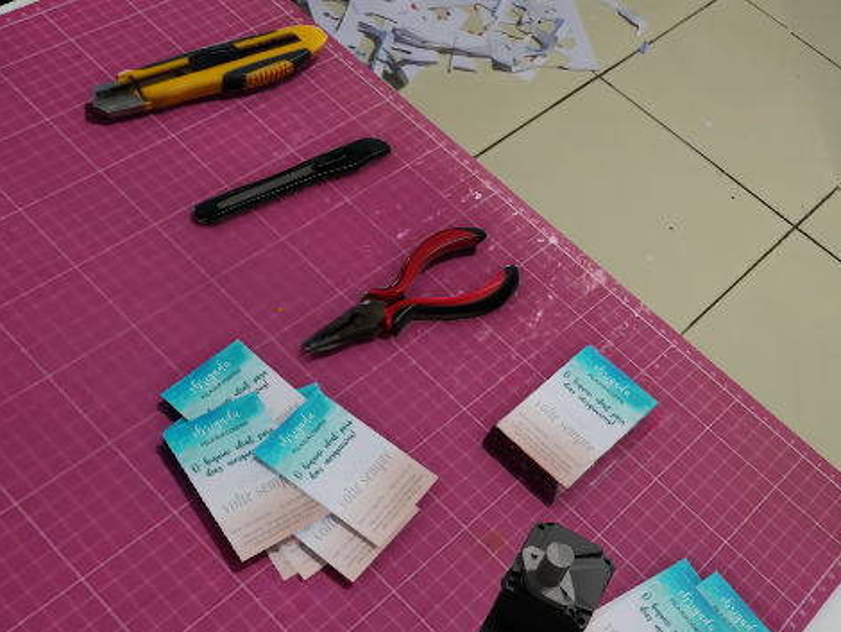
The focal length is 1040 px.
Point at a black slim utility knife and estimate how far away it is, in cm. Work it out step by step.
Position in the image: (358, 158)
Opposite edges: (195, 215), (387, 143)
Size in the image = √((387 - 195)² + (215 - 143)²) = 205 px
Physical size ≈ 13.0 cm
Distance = focal length × physical size / size in the image = 1040 × 13.0 / 205 = 66.0 cm
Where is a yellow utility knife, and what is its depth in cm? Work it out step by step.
Position in the image: (188, 83)
Opposite edges: (93, 100), (325, 42)
Size in the image = √((325 - 93)² + (100 - 42)²) = 239 px
Physical size ≈ 14.8 cm
Distance = focal length × physical size / size in the image = 1040 × 14.8 / 239 = 64.4 cm
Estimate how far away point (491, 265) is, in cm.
63.0
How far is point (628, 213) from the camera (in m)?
1.766
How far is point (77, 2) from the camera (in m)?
0.673
